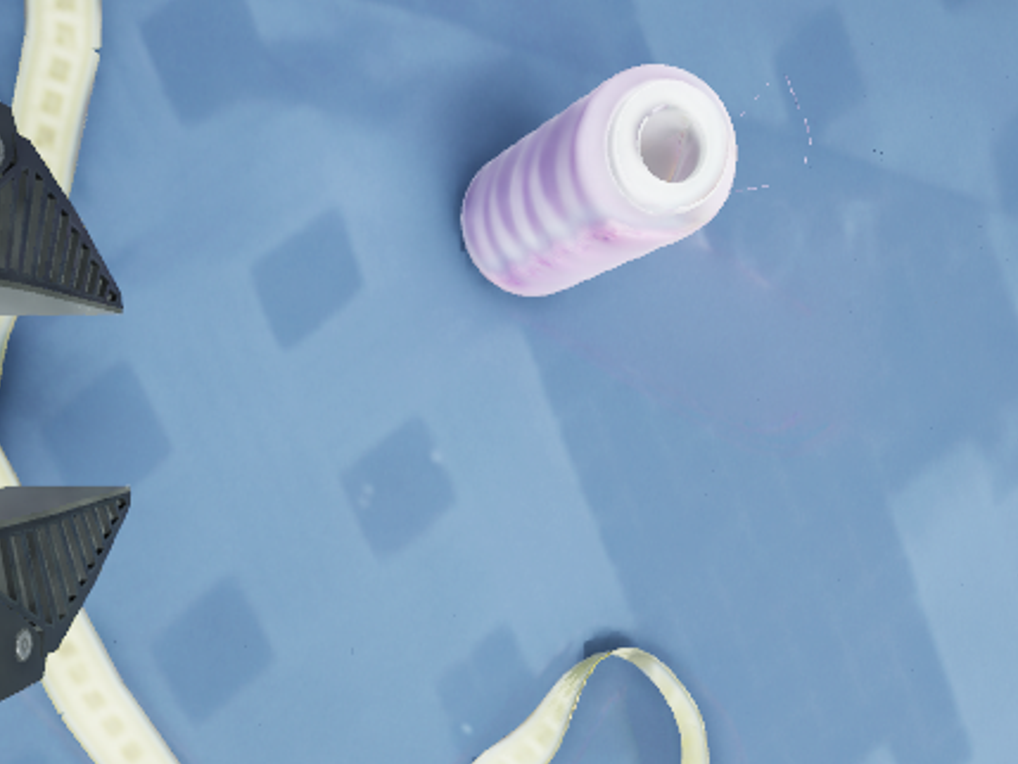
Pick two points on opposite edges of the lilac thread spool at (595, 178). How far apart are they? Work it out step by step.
Real size ≈ 4.0 cm
Opposite edges: (562, 111), (635, 258)
Apparent size = √((635 − 562)² + (258 − 111)²) = 164 px
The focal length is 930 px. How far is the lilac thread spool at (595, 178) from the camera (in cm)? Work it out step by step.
Distance = focal length × real size / apparent size = 930 × 4.0 / 164 = 22.7 cm
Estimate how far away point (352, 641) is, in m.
0.315
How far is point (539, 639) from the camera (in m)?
0.331
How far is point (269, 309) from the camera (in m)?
0.298
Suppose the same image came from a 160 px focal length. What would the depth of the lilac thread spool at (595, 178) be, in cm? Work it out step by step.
Distance = focal length × real size / apparent size = 160 × 4.0 / 164 = 3.9 cm
